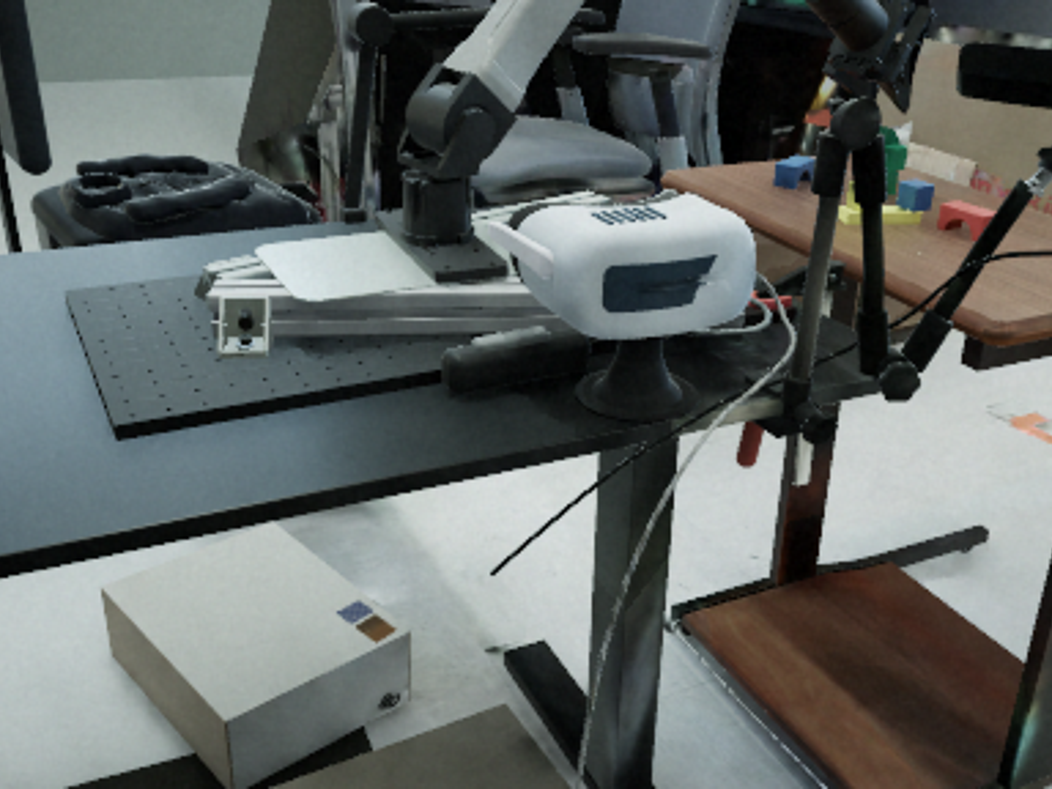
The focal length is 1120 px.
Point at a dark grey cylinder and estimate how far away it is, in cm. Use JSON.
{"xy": [519, 360], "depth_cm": 89.2}
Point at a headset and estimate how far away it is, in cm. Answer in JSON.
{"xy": [713, 269], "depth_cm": 82.8}
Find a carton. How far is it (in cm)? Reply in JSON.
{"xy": [245, 631], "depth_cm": 155.1}
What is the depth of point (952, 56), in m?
1.514
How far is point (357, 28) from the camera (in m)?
1.229
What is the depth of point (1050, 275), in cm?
113.5
